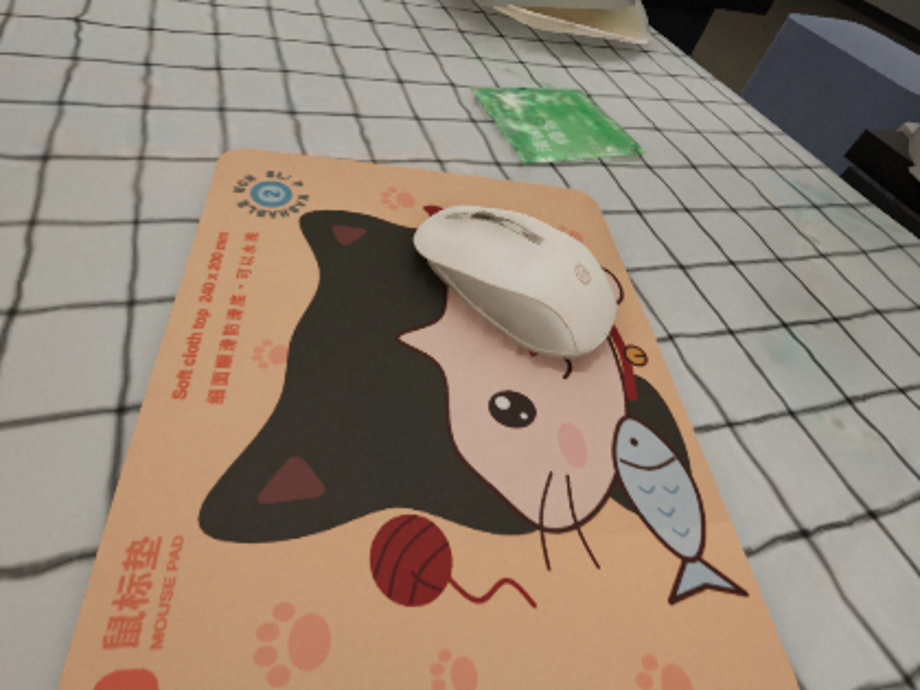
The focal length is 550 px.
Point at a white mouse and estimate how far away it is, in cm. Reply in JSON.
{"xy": [522, 288], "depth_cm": 22.0}
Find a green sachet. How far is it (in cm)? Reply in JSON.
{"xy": [581, 123], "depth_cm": 38.1}
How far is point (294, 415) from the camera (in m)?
0.190
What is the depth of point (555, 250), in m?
0.228
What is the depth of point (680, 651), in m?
0.165
